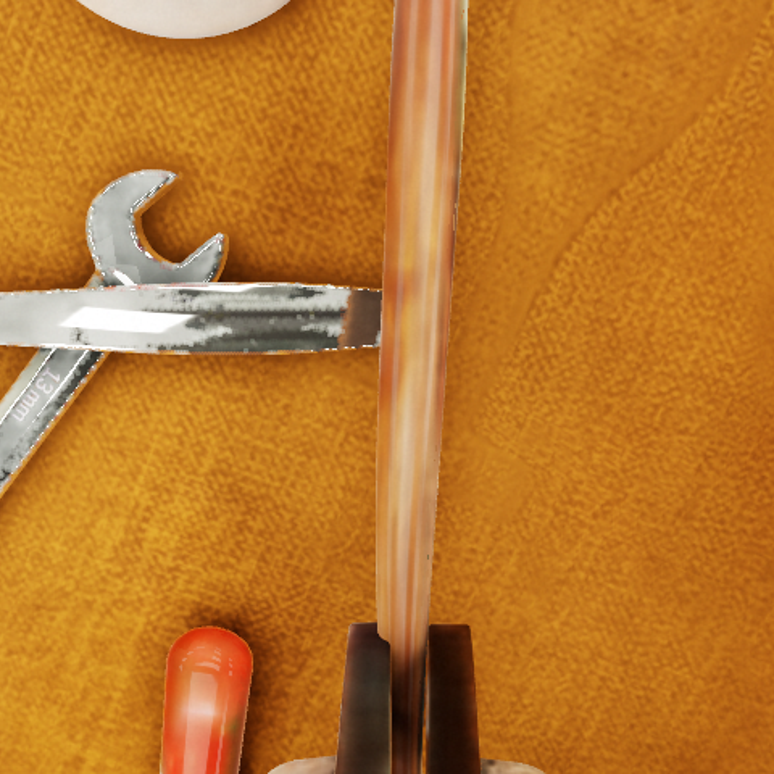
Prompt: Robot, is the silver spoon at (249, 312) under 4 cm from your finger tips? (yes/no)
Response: No

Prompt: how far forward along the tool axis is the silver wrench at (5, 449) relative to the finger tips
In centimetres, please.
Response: 3.9 cm

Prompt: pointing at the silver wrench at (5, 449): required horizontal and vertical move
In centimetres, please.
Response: 8.3 cm to the left, 2.4 cm up

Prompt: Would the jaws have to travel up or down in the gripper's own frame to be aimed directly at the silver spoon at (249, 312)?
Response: Up

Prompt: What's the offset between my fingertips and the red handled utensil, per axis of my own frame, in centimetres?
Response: 4.2 cm to the left, 2.0 cm down, 1.9 cm forward

